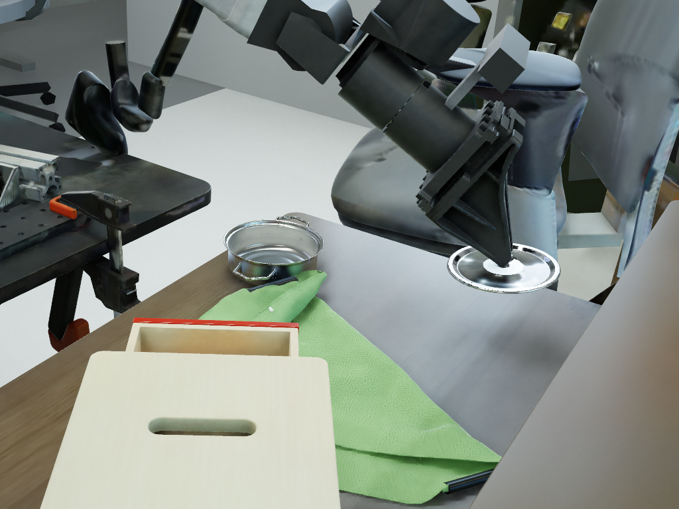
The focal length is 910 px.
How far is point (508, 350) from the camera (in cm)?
81.1
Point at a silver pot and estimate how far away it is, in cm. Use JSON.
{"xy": [263, 248], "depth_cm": 95.0}
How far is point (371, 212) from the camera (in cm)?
155.3
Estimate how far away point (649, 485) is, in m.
0.469
